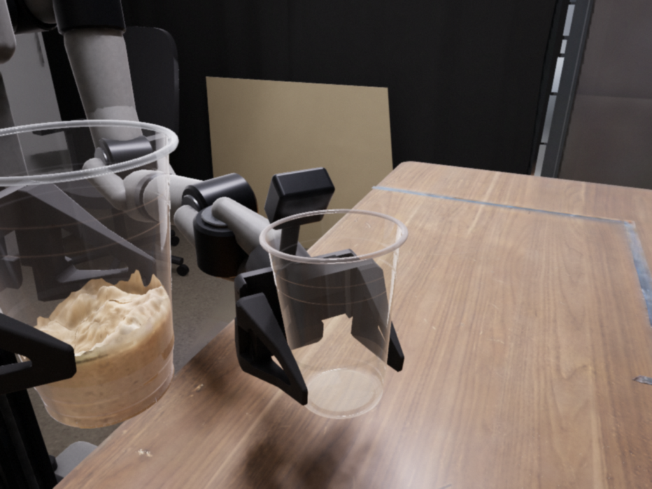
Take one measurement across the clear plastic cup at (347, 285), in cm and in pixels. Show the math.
True span ≈ 13.9 cm
Edges: (326, 209), (379, 401)
Span in the image = √((379 - 326)² + (401 - 209)²) = 199 px
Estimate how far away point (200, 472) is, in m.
0.409
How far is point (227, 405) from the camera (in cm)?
47.8
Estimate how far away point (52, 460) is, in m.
1.205
